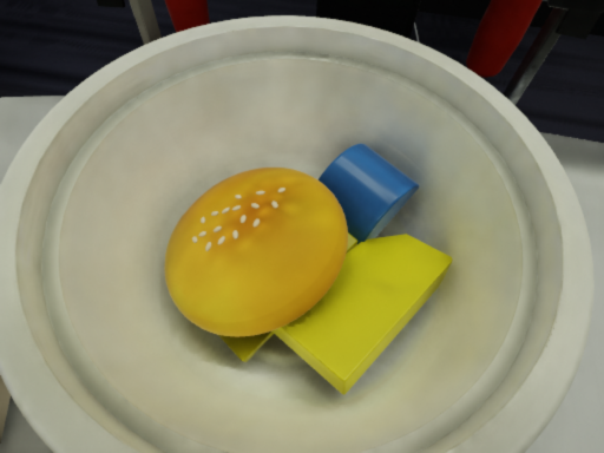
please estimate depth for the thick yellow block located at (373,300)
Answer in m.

0.124 m

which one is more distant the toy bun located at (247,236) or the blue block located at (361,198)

The blue block

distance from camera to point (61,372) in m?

0.079 m

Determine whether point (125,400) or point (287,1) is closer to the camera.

Point (125,400)

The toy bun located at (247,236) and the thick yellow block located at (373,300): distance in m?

0.046 m

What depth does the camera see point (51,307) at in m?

0.091 m

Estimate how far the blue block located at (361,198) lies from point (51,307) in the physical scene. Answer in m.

0.102 m

